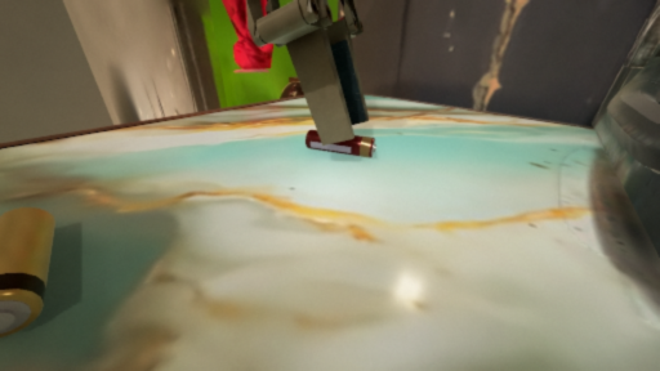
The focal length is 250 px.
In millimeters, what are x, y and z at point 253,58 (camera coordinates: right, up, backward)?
(-244, 405, -782)

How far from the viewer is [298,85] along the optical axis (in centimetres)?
120.1

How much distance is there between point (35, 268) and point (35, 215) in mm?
30

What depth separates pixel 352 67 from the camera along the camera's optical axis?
166mm

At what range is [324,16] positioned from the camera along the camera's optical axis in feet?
0.375

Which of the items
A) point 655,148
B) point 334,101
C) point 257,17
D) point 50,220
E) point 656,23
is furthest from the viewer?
point 656,23

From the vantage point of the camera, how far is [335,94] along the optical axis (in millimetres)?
133

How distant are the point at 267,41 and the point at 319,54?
0.026 meters

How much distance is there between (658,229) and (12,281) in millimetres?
215

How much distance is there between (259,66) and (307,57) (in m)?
0.786

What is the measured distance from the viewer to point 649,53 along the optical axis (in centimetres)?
17.9

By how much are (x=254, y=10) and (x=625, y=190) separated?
0.216m

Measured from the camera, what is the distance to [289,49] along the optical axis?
0.421ft

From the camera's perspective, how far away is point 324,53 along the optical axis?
4.89 inches

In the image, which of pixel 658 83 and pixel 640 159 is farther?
pixel 658 83

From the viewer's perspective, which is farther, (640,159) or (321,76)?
(321,76)

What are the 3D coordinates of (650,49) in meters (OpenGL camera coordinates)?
(0.233, 0.099, -0.178)

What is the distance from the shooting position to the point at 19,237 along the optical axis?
0.076 m

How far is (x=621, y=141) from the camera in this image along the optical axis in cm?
9.1

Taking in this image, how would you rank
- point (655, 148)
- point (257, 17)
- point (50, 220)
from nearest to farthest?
point (655, 148) → point (50, 220) → point (257, 17)

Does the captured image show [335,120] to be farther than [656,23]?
No

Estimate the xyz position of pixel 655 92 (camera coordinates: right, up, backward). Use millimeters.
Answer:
(157, 45, -119)

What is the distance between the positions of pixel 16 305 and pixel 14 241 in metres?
0.025
